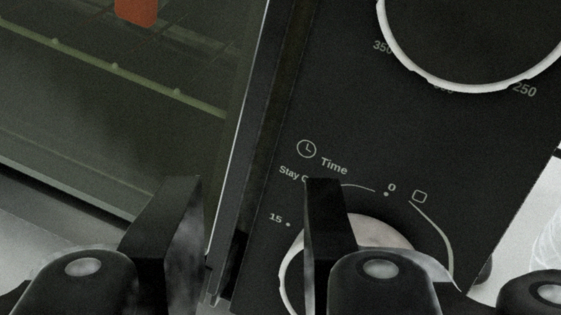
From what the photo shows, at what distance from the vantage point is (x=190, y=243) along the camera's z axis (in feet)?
0.317

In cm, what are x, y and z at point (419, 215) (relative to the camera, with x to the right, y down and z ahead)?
(3.9, 1.6, 16.2)

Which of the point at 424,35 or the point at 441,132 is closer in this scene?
the point at 424,35

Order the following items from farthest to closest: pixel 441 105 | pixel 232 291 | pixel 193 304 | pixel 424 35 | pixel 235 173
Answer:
pixel 232 291
pixel 235 173
pixel 441 105
pixel 424 35
pixel 193 304

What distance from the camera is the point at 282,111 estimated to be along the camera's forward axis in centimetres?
17.1

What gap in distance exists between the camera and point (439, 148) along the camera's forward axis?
0.151 m

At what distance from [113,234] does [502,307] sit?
161mm

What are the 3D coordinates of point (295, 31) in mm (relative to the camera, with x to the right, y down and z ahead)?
(4, -35, 159)

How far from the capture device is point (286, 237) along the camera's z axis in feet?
0.596

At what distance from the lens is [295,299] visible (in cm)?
16.8

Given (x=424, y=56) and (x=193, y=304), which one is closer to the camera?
(x=193, y=304)

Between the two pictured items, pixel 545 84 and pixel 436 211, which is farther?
pixel 436 211

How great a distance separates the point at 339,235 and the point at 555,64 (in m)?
0.081

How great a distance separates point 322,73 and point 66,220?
0.365ft

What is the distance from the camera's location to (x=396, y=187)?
160 millimetres

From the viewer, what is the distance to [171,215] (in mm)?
89

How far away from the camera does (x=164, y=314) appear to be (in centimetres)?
7.7

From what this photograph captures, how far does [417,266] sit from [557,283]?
0.015m

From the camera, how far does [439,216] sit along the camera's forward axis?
160 mm

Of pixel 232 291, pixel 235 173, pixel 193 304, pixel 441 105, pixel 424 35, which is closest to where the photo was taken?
pixel 193 304

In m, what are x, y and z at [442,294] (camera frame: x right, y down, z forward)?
(0.021, 0.017, 0.073)

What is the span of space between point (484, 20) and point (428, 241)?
0.235 ft

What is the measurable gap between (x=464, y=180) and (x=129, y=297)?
0.111 m
